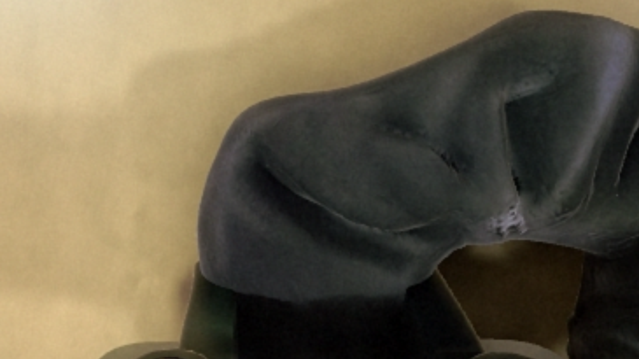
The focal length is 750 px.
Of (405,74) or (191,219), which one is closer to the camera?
(405,74)

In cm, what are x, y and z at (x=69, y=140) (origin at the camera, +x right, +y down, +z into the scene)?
(-4.7, -0.7, 13.8)

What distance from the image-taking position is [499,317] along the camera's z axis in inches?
6.09

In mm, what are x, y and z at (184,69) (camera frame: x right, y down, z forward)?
(-25, -20, 136)

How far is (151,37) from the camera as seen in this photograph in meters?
0.134

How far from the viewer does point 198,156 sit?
0.141m

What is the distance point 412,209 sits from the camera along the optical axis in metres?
0.110

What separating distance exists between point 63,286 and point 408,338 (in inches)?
2.84

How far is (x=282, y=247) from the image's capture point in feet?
0.371

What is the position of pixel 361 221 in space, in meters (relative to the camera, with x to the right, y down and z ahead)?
(0.006, 0.006, 0.110)

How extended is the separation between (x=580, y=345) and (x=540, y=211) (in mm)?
30

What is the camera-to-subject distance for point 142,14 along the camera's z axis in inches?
5.22

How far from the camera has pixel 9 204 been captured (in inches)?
5.55

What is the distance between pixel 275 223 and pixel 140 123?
0.041 metres

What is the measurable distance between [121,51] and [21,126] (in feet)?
0.079

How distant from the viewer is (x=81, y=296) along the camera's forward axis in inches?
5.80

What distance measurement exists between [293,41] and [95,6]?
0.116ft

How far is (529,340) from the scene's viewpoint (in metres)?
0.157
